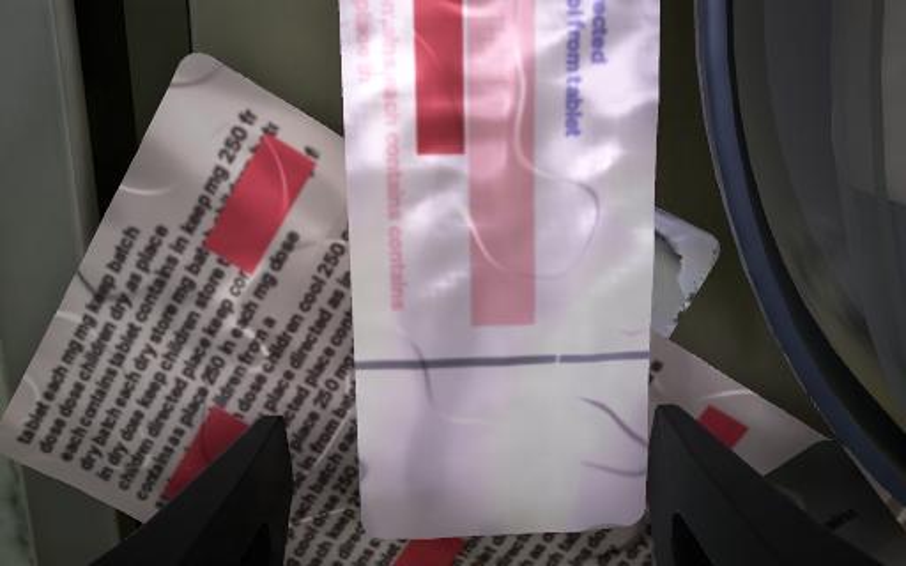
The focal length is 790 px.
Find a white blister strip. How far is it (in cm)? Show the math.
Position in the image: (464, 328)
Opposite edges: (350, 269), (652, 269)
Size in pixels = 652 - 350 = 302 px
Physical size ≈ 4.2 cm
Distance from the camera = focal length × physical size / size in pixels = 790 × 4.2 / 302 = 11.0 cm
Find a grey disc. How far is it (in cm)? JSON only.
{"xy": [783, 310], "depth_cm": 9.6}
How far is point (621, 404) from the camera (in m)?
0.114
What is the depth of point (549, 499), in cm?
11.5
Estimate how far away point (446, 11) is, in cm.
10.2
